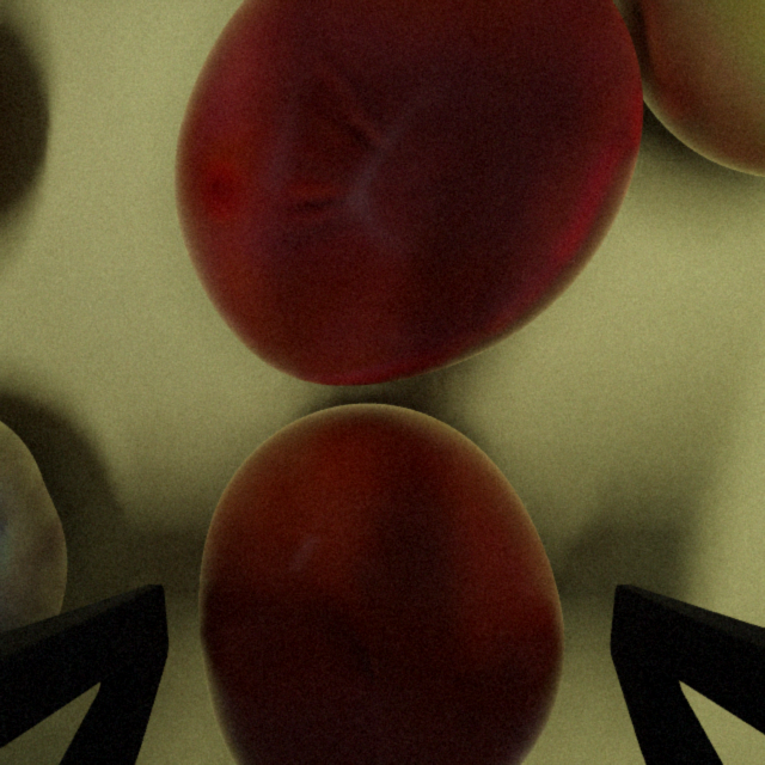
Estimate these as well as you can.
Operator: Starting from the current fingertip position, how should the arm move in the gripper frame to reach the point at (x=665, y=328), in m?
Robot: 0.06 m to the right, 0.05 m up, 0.03 m forward
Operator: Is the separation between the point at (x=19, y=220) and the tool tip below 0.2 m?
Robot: yes
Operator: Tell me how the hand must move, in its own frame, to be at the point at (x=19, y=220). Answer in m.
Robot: 0.08 m to the left, 0.07 m up, 0.04 m forward
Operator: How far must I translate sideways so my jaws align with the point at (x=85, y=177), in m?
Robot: 0.06 m to the left
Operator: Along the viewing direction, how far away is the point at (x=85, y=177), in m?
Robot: 0.14 m
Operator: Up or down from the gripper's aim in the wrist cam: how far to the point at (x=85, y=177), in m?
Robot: 0.08 m up
